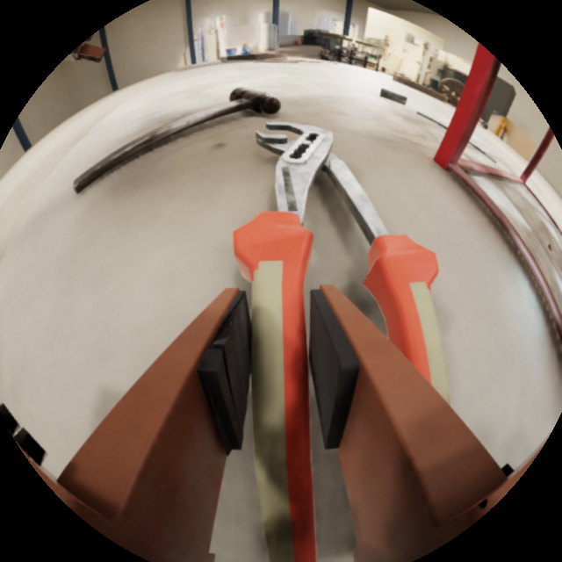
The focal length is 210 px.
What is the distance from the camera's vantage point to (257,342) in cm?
6.1

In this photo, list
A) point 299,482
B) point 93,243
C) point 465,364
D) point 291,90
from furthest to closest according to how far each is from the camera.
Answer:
point 291,90, point 93,243, point 465,364, point 299,482

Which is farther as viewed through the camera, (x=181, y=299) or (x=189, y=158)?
(x=189, y=158)

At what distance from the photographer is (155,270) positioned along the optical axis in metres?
0.106

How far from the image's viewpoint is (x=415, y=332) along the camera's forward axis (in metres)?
0.062

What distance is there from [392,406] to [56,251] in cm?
23.6

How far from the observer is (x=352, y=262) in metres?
0.112

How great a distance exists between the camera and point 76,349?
7.9cm

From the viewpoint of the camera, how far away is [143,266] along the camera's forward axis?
10.7cm

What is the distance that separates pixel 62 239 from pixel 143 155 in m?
0.129

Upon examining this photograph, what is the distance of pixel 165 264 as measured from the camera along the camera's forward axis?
0.355ft

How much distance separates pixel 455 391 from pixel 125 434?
0.431 ft

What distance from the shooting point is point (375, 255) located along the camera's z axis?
0.084 m

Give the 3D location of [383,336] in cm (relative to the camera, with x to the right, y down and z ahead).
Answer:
(1.7, 0.9, 3.3)

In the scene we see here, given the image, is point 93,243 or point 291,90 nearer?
point 93,243

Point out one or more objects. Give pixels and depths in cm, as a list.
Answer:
- red handled pliers (286, 257): 7.3 cm
- hammer (272, 105): 20.6 cm

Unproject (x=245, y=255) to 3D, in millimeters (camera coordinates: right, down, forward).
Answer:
(-12, -9, 74)

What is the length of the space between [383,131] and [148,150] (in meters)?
0.314
